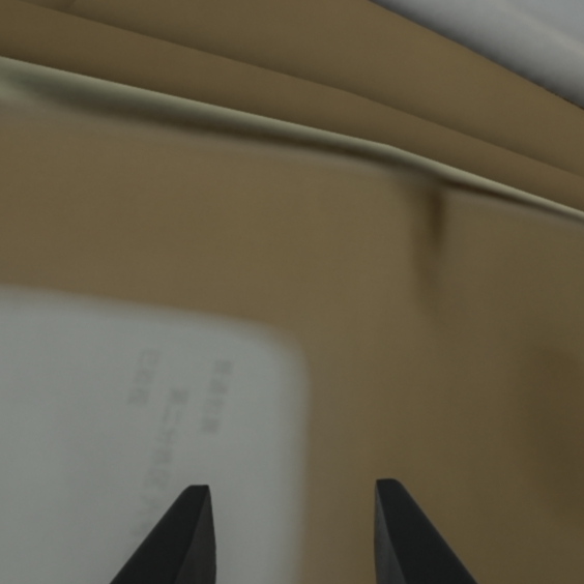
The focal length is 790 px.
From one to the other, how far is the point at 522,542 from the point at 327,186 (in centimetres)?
9.7

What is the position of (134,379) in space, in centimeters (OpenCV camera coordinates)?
(-3.4, 1.9, 17.3)

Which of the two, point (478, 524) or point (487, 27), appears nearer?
point (478, 524)

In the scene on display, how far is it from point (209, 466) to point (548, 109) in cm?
17.8

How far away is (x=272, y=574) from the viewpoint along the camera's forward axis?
15.9 centimetres

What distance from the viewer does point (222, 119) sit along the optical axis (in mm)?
210

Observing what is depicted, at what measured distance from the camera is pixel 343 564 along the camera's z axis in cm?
16.2

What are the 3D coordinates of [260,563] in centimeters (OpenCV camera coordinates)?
(-0.6, 5.3, 15.9)

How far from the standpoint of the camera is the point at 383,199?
0.678 ft

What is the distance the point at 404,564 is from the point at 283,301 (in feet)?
0.356

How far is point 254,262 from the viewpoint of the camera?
191mm

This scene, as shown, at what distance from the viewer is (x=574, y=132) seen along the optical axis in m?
0.267

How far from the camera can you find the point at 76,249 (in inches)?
7.30

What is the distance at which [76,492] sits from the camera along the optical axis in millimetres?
160

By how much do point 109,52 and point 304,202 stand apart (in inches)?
3.01

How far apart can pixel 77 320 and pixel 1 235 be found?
0.028 metres

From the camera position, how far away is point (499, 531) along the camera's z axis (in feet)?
0.570

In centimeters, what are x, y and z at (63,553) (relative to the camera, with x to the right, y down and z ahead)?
(-4.3, 4.9, 15.5)
